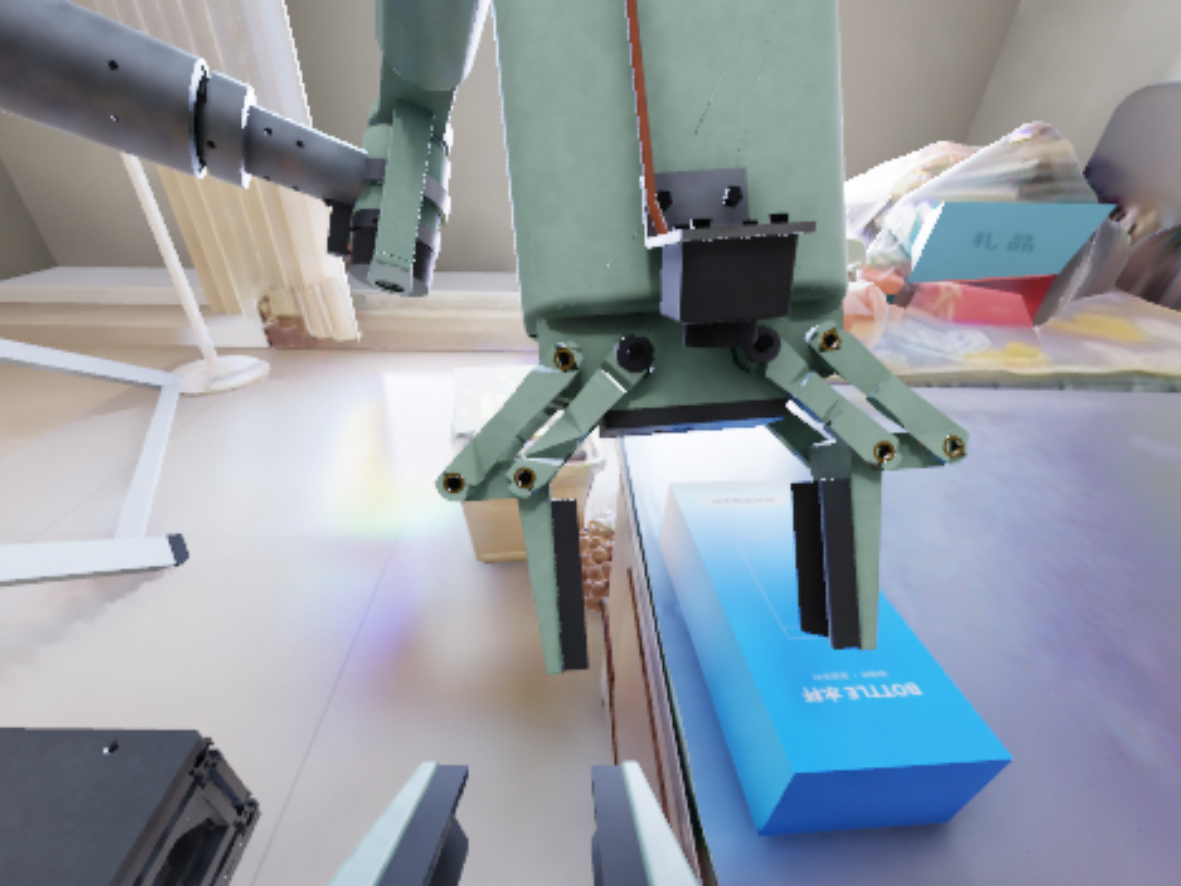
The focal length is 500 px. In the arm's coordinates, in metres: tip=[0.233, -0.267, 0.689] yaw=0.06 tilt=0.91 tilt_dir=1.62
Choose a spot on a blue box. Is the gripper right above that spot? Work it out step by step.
Blue box: at (870, 728)
Going straight down, the gripper lands: below the image
Error right in the image ≈ 0.119 m
Error up in the image ≈ 0.042 m
Image right, in the arm's axes = (cos(yaw), sin(yaw)) = (cos(0.06), sin(0.06)) = (0.998, 0.060)
Image up, in the arm's axes = (-sin(yaw), cos(yaw)) = (-0.060, 0.998)
Move = error right × image right + error up × image up = 0.119 × (0.998, 0.060) + 0.042 × (-0.060, 0.998) = (0.116, 0.049) m
New position = tip + move = (0.233, -0.267) + (0.116, 0.049) = (0.349, -0.218) m
Length of the move = √(0.116² + 0.049²) = 0.126 m
Lined up (within 0.02 m)? 0.126 ≥ 0.02, so no
